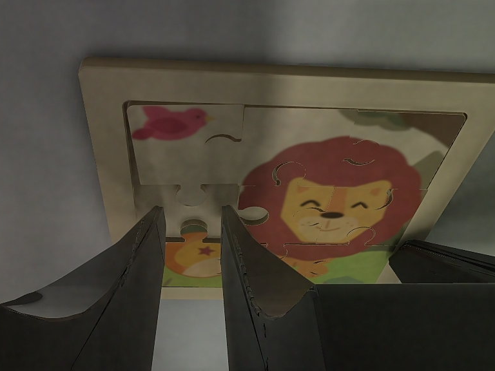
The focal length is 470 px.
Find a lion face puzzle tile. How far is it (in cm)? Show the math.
Position in the image: (394, 223)
Endpoints: (293, 215), (413, 217)
Size in the image = sqrt((413 - 293)**2 + (217 - 215)**2) = 120 px
Actual size ~ 4.0 cm
Distance = focal length * actual size / size in the image = 470 * 4.0 / 120 = 15.7 cm
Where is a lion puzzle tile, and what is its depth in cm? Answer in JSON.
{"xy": [302, 252], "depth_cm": 17.0}
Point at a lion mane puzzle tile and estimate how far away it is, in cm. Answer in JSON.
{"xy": [394, 133], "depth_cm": 12.8}
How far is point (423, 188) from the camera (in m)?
0.145
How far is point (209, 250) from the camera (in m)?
0.167
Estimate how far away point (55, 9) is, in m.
0.105
